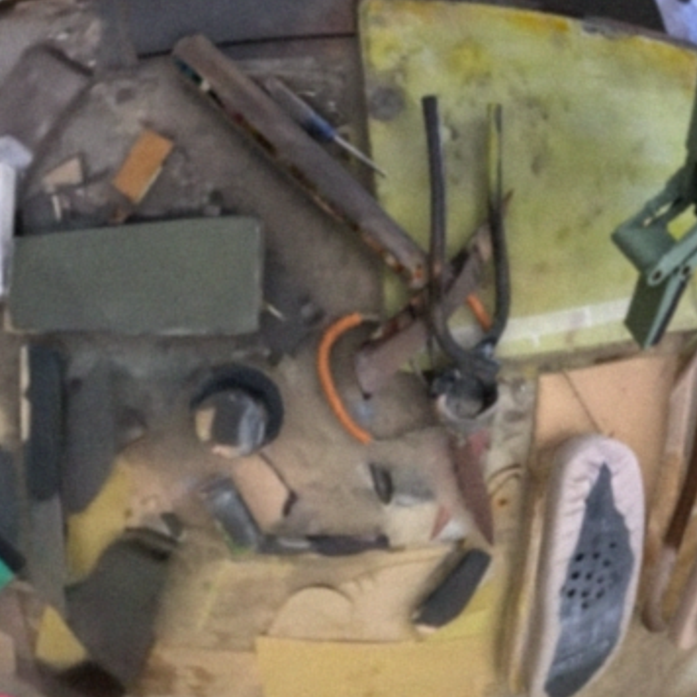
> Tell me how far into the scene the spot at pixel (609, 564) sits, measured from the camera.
about 28.5 cm
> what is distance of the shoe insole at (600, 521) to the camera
about 27.7 cm
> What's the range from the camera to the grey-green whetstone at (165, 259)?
about 25.0 cm
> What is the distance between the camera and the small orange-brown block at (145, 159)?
about 25.9 cm
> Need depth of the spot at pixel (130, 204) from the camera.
about 26.9 cm
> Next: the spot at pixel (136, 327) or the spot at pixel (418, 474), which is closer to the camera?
the spot at pixel (136, 327)
